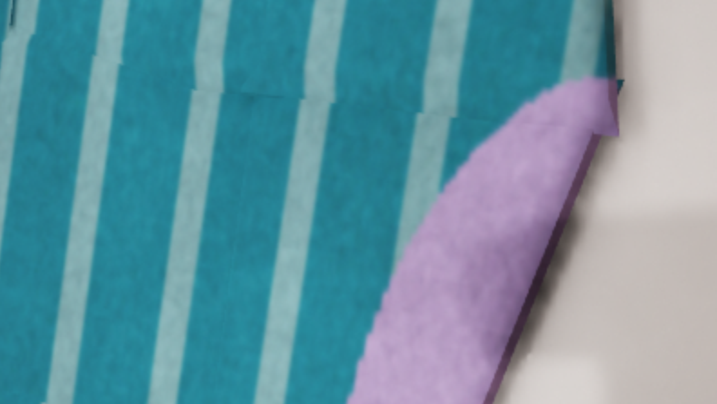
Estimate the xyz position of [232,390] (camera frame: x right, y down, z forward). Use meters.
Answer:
(-0.026, 0.040, 0.201)

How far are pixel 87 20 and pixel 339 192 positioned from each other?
74mm

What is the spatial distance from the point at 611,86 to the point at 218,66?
0.273ft

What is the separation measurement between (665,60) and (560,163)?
0.087 ft

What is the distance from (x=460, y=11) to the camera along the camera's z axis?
18.0 cm

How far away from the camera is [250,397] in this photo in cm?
19.9

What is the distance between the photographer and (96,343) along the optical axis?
21.6 cm

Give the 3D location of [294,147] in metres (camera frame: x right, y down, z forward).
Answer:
(-0.013, -0.011, 0.197)

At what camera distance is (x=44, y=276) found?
8.74 inches

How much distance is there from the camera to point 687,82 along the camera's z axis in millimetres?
168

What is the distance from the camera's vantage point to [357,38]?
7.45 inches

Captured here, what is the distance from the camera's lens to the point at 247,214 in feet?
0.661

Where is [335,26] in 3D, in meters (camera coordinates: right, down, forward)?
(-0.004, -0.034, 0.192)

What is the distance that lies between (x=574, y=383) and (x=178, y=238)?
90mm

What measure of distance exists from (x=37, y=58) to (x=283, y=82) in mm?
64

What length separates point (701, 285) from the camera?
164 millimetres

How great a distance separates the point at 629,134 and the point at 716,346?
1.62 inches

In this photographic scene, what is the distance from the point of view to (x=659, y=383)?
0.165m
